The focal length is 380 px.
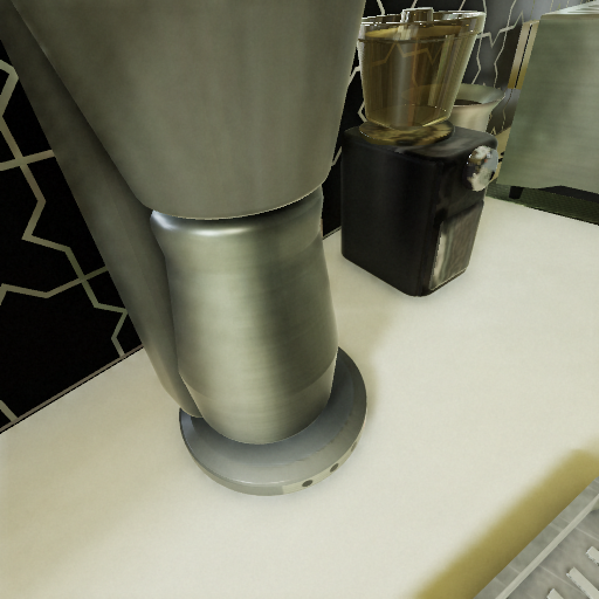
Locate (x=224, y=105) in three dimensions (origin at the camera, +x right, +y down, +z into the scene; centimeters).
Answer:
(-2.7, -7.0, 13.7)

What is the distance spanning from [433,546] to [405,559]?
22mm

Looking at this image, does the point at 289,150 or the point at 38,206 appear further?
the point at 38,206

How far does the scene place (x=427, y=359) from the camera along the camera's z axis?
389 millimetres

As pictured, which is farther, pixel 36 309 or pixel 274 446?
pixel 36 309

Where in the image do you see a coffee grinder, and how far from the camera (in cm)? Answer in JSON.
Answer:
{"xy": [392, 183], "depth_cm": 40.5}

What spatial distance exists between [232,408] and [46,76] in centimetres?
20.3

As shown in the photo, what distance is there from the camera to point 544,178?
585 mm

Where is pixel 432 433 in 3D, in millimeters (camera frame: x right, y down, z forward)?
(113, 114, 326)

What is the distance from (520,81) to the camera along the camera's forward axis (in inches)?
31.96

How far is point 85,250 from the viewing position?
13.43 inches

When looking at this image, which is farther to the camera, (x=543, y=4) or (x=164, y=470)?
(x=543, y=4)

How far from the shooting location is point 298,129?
157mm

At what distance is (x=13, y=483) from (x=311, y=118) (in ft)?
1.205

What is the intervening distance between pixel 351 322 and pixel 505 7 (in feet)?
2.265

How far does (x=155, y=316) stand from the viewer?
0.242 m

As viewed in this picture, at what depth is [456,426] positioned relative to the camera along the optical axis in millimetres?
329

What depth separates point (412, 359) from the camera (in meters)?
0.390
